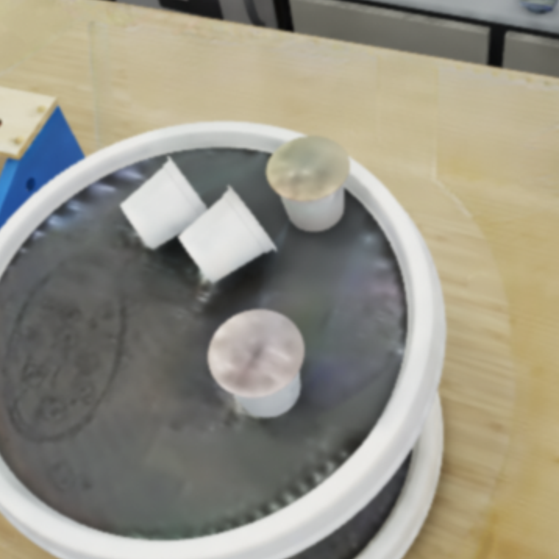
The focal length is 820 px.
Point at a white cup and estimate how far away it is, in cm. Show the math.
Position in the image: (261, 375)
Opposite edges: (224, 322), (298, 395)
Apparent size = sqrt((298 - 224)**2 + (395 - 322)**2) = 104 px
Real size ~ 5.7 cm
Depth = focal length * real size / apparent size = 820 * 5.7 / 104 = 44.9 cm
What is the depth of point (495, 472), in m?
0.583
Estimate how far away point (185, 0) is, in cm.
120.1
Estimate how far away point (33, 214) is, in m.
0.574
